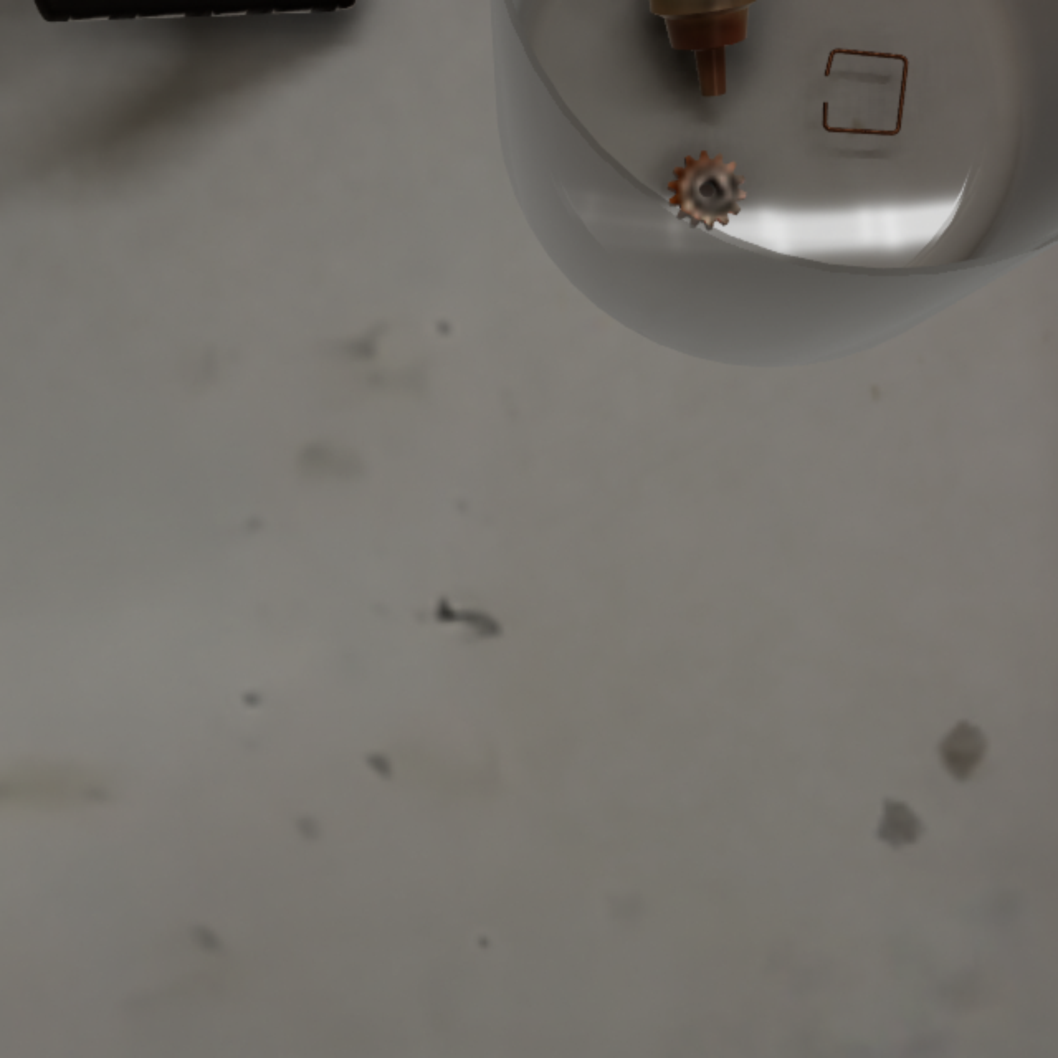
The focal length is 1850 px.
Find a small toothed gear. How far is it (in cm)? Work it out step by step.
Location: (710, 167)
Edges: (674, 168), (738, 200)
Span in the image = sqrt((738 - 674)^2 + (200 - 168)^2) = 72 px
Actual span ≈ 1.1 cm
Depth = focal length * actual span / span in the image = 1850 * 1.1 / 72 = 28.3 cm
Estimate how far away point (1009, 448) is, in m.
0.277
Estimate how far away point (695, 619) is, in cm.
27.7
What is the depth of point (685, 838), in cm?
27.6
